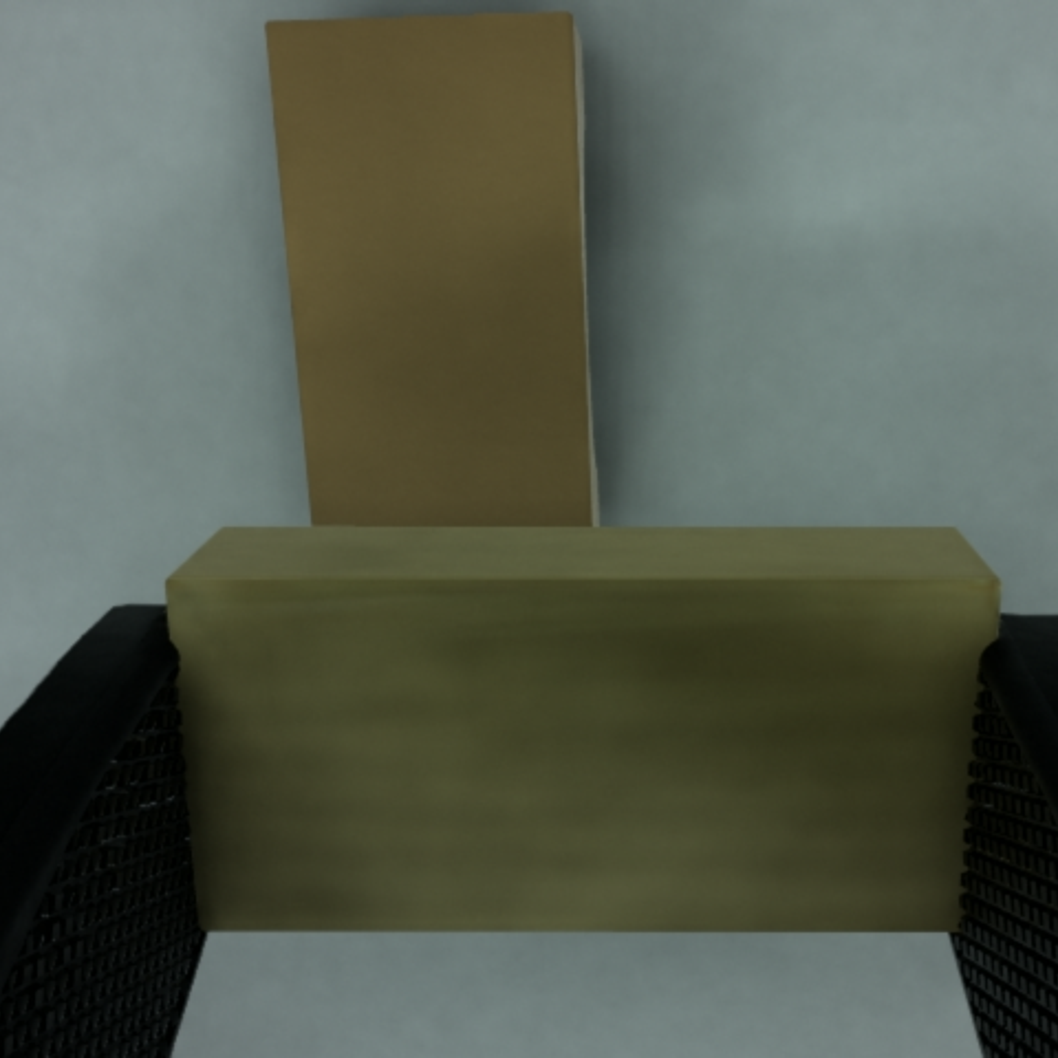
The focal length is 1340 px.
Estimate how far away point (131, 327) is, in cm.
15.8
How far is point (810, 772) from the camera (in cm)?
9.6
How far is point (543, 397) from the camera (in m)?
0.133
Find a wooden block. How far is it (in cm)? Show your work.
Pixel: (622, 779)
Edges: (179, 729), (972, 729)
Size in pixels = 972 - 179 = 793 px
Physical size ≈ 5.6 cm
Distance = focal length × physical size / size in pixels = 1340 × 5.6 / 793 = 9.5 cm
